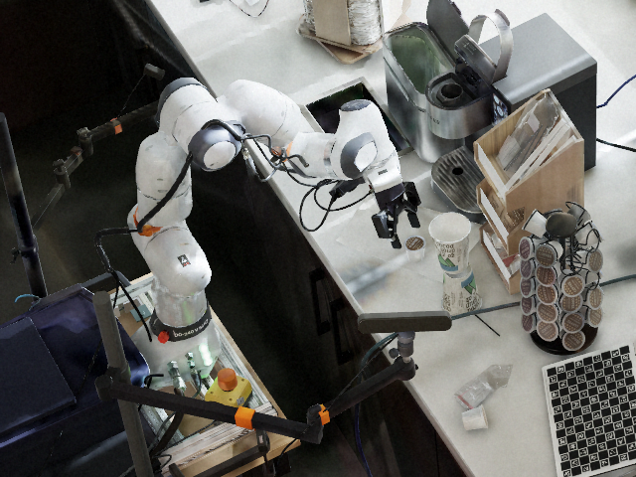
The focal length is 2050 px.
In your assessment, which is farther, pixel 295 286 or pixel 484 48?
pixel 295 286

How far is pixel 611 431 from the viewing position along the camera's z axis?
4116mm

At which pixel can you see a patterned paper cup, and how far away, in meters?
(453, 260), 4.303 meters

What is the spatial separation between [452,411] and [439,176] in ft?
2.10

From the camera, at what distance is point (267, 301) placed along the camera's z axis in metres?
5.42

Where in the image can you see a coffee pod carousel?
(561, 224)

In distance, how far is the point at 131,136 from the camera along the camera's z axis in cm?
612.9

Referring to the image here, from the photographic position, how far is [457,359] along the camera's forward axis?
4335 mm

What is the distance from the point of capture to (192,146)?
3.98m

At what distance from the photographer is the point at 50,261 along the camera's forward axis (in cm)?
582.3

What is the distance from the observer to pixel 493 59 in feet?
14.65

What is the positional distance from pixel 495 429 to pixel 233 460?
55.9 cm

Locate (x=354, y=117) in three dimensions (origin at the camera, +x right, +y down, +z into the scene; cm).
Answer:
(7.6, -25.3, 429.4)

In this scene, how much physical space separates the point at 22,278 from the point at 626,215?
1.97 metres

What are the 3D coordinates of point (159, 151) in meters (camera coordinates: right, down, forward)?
(-0.312, -0.171, 4.024)

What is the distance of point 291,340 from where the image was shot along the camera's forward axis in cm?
532.7

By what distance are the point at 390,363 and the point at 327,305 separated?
37.9cm

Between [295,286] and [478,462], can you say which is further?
[295,286]

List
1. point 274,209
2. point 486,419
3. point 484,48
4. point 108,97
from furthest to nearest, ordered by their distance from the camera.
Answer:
point 108,97, point 274,209, point 484,48, point 486,419
